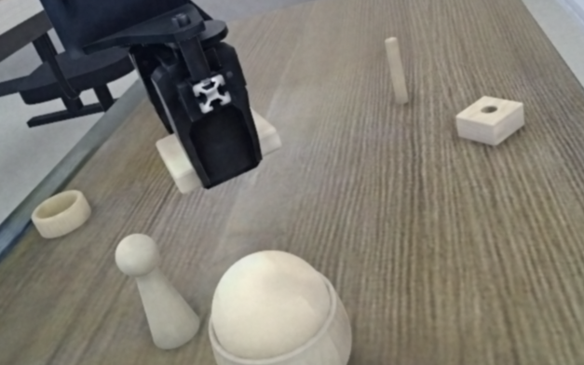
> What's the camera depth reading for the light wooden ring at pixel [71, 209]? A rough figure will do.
40 cm
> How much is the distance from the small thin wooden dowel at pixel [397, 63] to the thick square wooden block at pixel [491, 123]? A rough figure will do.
10 cm
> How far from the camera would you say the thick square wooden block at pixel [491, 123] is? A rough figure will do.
34 cm
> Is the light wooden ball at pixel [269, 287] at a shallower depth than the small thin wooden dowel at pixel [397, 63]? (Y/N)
Y
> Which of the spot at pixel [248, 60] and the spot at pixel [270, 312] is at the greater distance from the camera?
The spot at pixel [248, 60]
